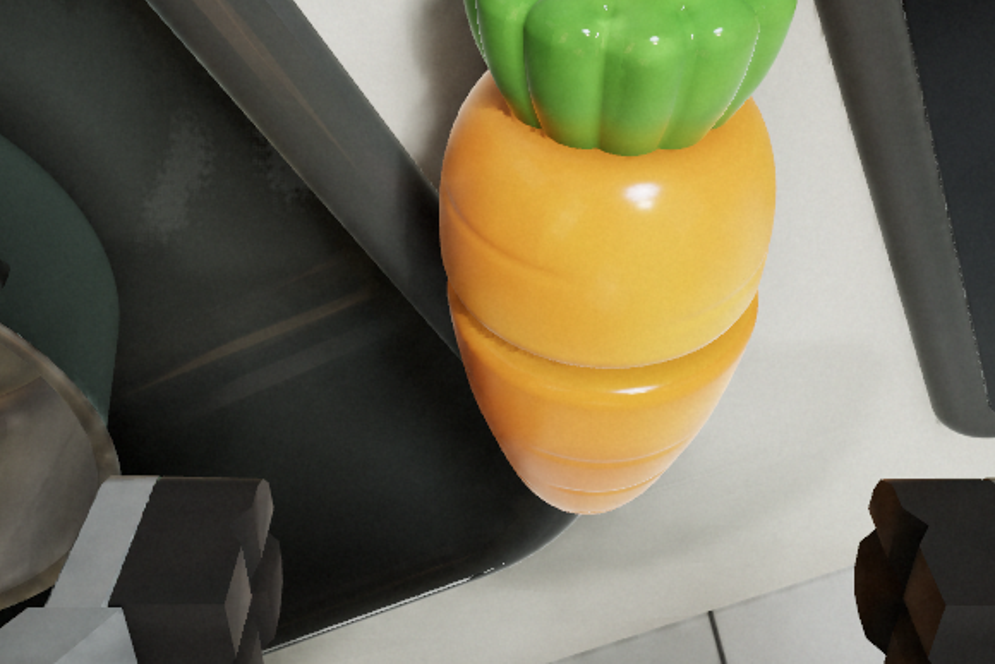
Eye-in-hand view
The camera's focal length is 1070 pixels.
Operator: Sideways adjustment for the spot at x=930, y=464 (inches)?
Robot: 3.0 inches right
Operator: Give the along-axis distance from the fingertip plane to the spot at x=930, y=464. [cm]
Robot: about 7.7 centimetres
